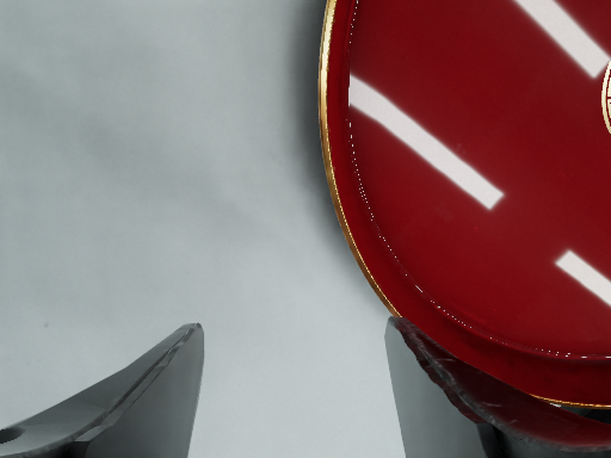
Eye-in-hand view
left shift needed to align gripper with the point at (406, 221)? Reply YES or NO. NO
How far is the point at (406, 221) from me, looking through this camera? Reply in plain English. I'd say 22.3cm.
Left or right of the claw is the point at (403, 202)? Reply in plain English. From what I can see, right.
Camera view: the point at (497, 226) left or right of the gripper? Reply in plain English. For the point at (497, 226), it's right.
How far ahead, along the approach direction, is the point at (497, 226) from the gripper fingers? Reply in plain English. 7.6cm from the fingertips.
how far do I still have to push forward to be even with the point at (403, 202)
Reply in plain English. 7.9cm forward.
